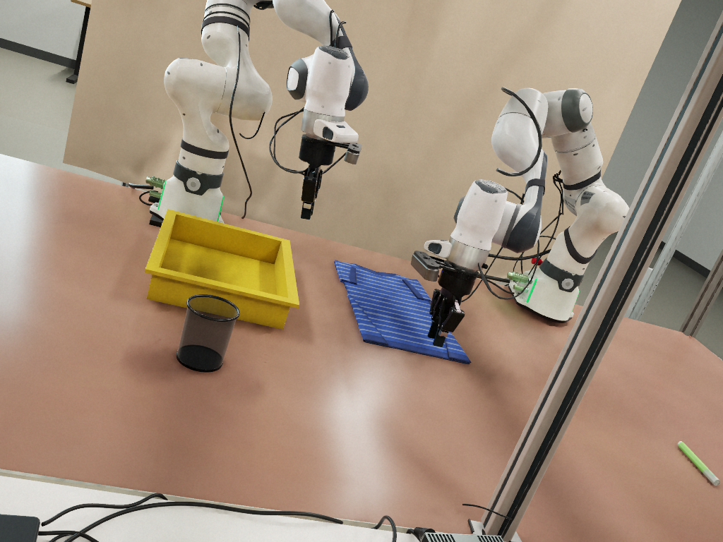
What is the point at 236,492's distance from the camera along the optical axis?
902 mm

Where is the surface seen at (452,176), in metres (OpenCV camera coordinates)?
(0.365, -0.379, 2.757)

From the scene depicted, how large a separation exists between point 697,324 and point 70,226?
1.971m

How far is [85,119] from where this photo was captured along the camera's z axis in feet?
7.959

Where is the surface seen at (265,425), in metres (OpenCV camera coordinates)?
(-0.149, 0.239, 1.061)

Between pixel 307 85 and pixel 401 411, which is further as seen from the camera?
pixel 307 85

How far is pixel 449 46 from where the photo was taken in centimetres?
254.2

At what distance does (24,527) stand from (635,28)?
8.918 ft

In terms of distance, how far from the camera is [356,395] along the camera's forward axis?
1235mm

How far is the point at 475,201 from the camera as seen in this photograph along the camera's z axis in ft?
4.557

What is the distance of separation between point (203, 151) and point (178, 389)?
73.4 centimetres

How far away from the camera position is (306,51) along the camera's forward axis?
97.07 inches

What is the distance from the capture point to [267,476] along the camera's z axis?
37.43 inches

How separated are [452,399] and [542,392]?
1.383ft

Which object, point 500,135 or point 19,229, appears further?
point 500,135

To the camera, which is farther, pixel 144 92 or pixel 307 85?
pixel 144 92

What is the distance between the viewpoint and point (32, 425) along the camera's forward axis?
894 millimetres
